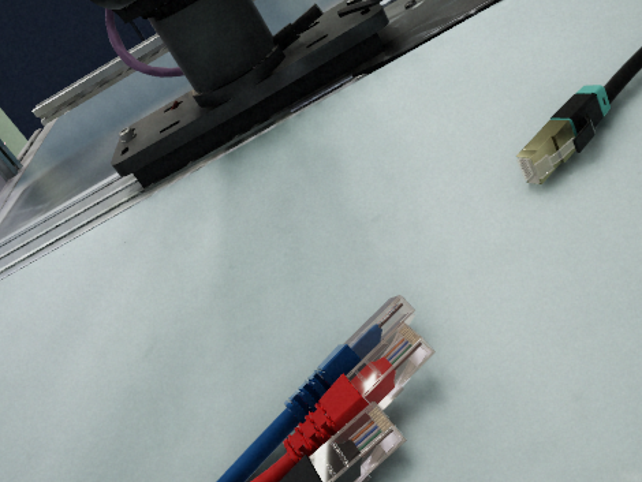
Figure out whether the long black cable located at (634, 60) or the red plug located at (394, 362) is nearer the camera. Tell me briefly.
Should be the red plug.
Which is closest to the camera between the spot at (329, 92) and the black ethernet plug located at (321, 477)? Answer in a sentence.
The black ethernet plug located at (321, 477) sits closer.
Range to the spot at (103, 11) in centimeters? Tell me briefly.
Around 176.0 cm.
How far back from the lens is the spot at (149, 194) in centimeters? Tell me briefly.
Estimated at 43.1 cm.
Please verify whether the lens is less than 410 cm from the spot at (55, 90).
yep
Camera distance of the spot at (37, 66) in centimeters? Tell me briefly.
Maybe 180.3 cm.
